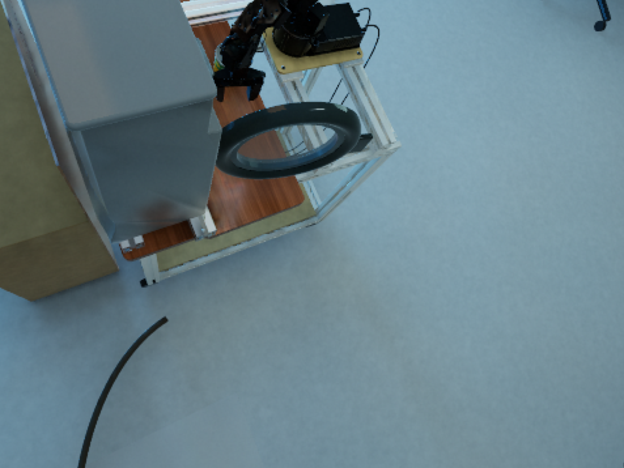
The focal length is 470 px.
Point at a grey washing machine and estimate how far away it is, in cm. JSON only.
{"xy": [155, 88], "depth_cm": 45.4}
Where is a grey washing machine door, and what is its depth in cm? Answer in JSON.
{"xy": [285, 148], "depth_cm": 79.6}
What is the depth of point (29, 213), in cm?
97.1
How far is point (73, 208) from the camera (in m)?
0.999
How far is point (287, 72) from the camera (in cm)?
101.2
